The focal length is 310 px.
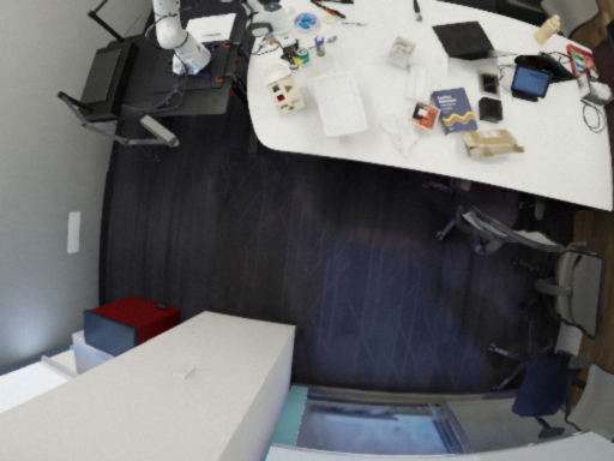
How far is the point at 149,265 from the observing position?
2.393m

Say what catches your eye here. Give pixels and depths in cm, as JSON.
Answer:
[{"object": "chair", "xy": [571, 282], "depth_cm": 135.6}, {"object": "brown cardboard box", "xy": [488, 139], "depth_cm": 131.5}, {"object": "black laptop", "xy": [458, 41], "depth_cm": 141.1}, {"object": "wooden shape sorter box", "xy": [293, 95], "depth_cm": 138.7}, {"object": "white lid", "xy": [337, 119], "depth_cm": 136.8}]

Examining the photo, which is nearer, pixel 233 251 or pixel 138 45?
pixel 138 45

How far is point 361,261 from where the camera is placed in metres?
2.206

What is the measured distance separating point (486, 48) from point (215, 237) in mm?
2292

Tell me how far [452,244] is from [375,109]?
1.220 metres

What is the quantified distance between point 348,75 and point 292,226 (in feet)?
3.922

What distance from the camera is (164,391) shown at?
3.278 ft

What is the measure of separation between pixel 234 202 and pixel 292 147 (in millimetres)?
956

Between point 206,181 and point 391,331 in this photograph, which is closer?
point 391,331

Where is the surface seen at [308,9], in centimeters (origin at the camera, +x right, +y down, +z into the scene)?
(1.1, -132.1, 152.4)

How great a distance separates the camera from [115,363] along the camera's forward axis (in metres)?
1.118

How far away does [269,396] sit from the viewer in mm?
1378

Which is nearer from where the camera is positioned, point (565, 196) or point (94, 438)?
point (94, 438)

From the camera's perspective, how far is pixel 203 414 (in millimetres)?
907

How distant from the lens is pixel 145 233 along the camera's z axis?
2.402 m

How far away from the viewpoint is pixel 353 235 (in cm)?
221.6

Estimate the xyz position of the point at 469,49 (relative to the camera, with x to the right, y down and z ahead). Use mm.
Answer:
(936, -1039, 1403)
